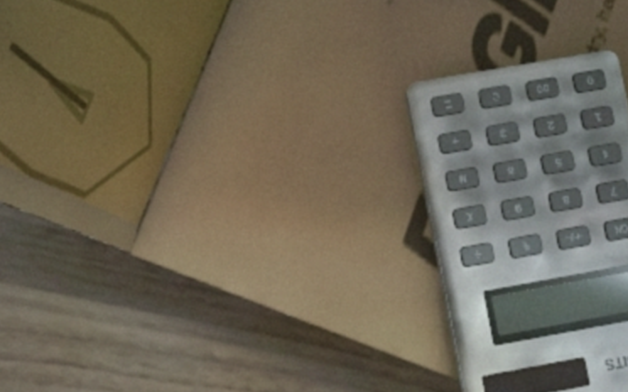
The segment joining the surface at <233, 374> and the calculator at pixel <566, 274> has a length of 0.13 m.
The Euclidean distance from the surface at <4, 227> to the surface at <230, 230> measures 0.12 m.
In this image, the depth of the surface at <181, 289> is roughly 0.29 m.
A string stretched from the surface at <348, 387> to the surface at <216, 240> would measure 0.11 m.
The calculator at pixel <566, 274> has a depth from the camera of 0.20 m.
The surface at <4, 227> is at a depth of 0.29 m.
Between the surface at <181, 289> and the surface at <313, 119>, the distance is 0.11 m.
